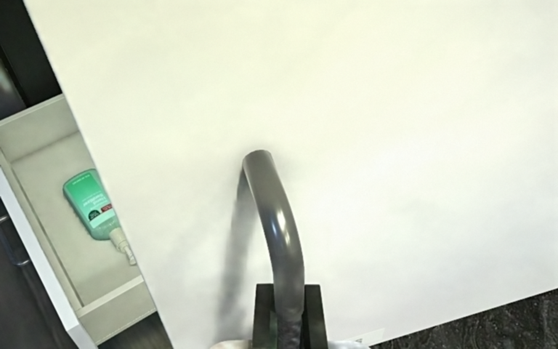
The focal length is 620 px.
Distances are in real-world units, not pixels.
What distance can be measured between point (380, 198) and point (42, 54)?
102.8 centimetres

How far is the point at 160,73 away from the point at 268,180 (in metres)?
0.04

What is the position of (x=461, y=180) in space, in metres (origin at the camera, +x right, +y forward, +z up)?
(0.061, 0.206, -0.002)

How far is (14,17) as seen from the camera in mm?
1018

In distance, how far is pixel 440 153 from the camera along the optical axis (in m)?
0.19

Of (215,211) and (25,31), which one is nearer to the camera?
(215,211)

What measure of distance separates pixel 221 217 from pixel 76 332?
0.76 meters

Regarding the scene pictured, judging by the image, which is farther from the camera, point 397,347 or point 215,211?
point 397,347

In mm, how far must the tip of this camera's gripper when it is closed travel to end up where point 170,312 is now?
47

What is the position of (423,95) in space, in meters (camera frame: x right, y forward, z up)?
(0.038, 0.164, 0.021)

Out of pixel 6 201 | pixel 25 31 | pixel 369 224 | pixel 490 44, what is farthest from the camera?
pixel 25 31

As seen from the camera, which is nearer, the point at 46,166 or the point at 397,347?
the point at 397,347

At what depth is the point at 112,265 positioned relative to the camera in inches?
40.99

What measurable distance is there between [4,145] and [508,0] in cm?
113.5

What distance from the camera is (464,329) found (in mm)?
790

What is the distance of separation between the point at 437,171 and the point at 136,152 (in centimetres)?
9.7

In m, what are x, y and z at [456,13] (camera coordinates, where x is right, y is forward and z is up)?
(0.041, 0.143, 0.037)

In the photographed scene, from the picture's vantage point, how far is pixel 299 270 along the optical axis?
0.15 meters

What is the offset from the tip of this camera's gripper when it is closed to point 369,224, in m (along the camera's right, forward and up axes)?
(0.028, 0.014, 0.026)

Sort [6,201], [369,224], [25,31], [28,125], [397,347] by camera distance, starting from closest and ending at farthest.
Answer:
[369,224]
[397,347]
[6,201]
[25,31]
[28,125]

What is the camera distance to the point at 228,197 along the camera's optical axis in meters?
0.17

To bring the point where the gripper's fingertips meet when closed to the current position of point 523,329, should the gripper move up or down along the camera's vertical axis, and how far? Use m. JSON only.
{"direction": "down", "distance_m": 0.154}

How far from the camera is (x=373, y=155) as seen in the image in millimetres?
179

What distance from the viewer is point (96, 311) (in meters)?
0.90

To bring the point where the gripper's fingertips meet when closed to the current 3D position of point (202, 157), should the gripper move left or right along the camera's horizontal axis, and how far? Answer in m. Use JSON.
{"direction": "left", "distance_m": 0.023}

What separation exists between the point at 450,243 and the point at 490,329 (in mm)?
607

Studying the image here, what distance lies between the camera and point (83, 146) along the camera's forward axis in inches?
46.99
